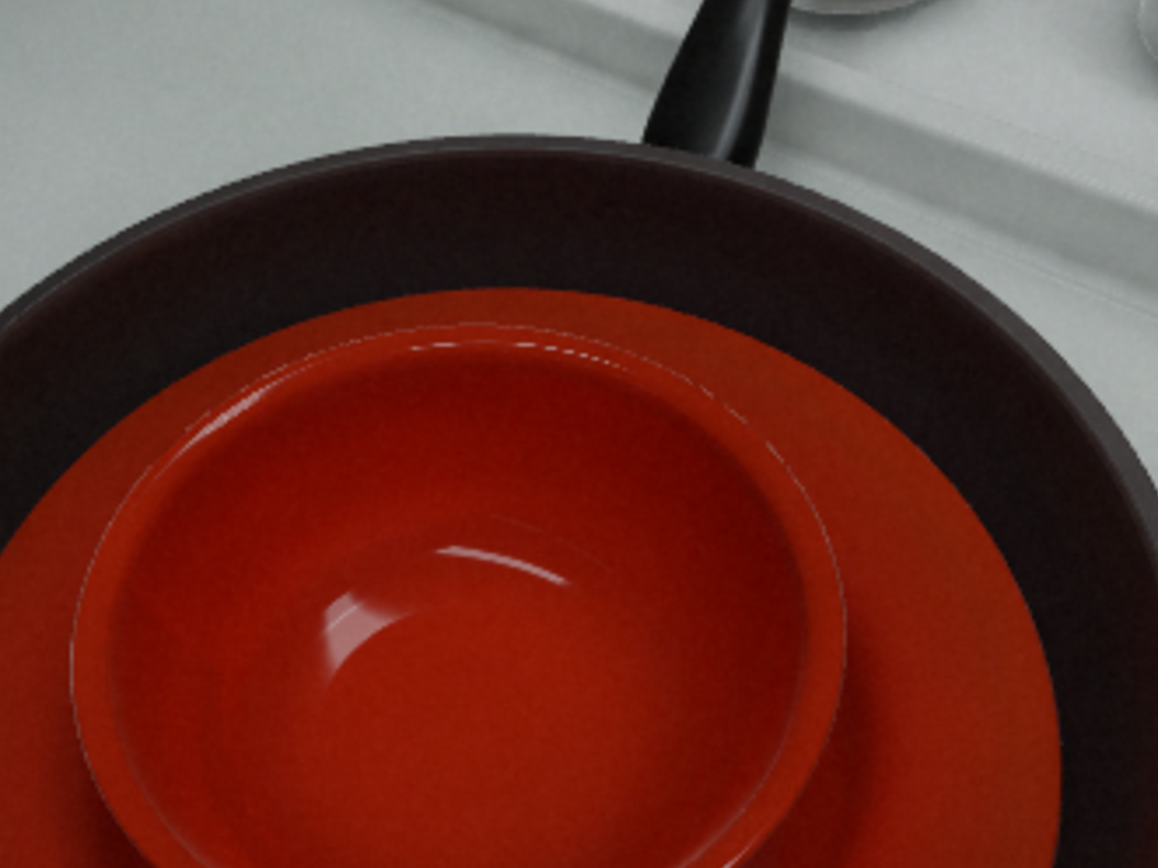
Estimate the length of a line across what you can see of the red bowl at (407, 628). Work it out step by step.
Actual size ≈ 16.2 cm
Opposite edges: (70, 654), (846, 654)
Size in the image = 846 - 70 = 776 px
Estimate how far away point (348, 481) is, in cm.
40.2
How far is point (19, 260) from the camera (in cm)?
51.8
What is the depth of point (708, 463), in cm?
36.7
